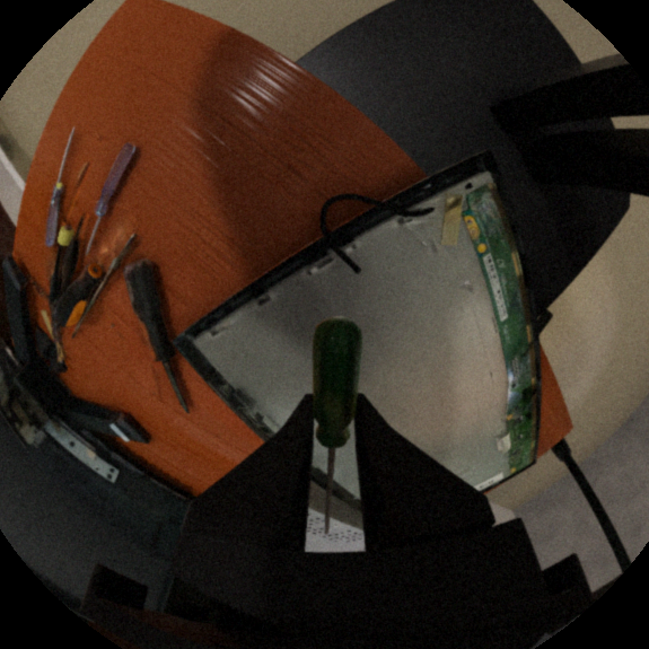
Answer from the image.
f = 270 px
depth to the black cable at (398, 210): 12.4 cm.
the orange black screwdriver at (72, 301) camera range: 15.0 cm.
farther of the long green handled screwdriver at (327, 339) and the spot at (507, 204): The spot at (507, 204).
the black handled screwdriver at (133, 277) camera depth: 14.3 cm.
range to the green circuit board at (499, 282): 14.4 cm.
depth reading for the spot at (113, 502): 21.1 cm.
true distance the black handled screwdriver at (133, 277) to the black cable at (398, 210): 16.5 cm.
